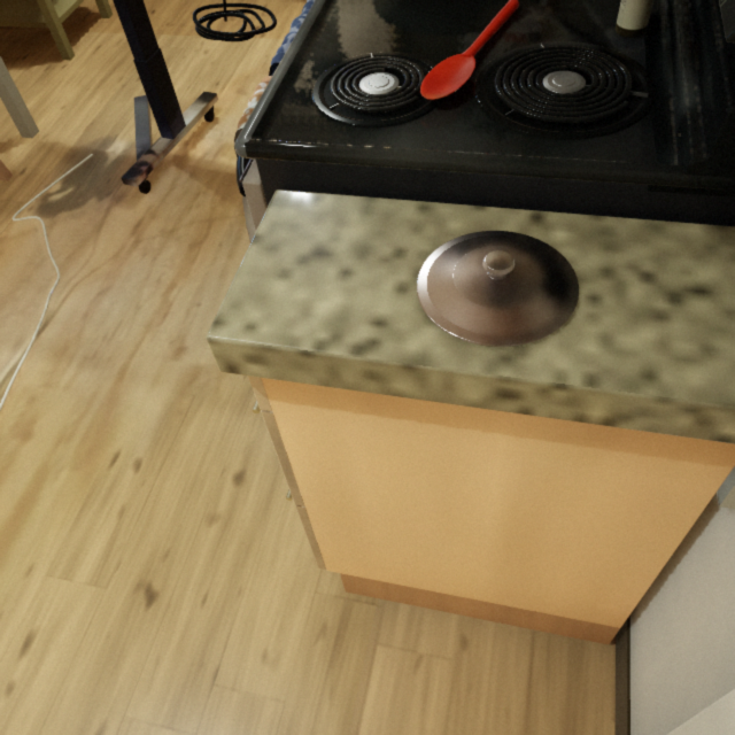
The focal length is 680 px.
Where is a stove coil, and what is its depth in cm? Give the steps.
Position in the image: (564, 108)
Edge pixels: (495, 77), (630, 90)
Size in the image = √((630 − 495)² + (90 − 77)²) = 136 px
True size ≈ 17.8 cm
Depth = focal length × true size / size in the image = 680 × 17.8 / 136 = 89.0 cm
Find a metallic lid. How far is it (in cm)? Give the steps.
Position in the image: (532, 275)
Edge pixels: (417, 288), (578, 288)
Size in the image = 578 − 417 = 161 px
True size ≈ 18.1 cm
Depth = focal length × true size / size in the image = 680 × 18.1 / 161 = 76.4 cm
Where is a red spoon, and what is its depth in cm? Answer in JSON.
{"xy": [431, 89], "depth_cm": 92.2}
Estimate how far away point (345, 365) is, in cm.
75.1
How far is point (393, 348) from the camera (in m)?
0.74
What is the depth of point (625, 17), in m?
0.97
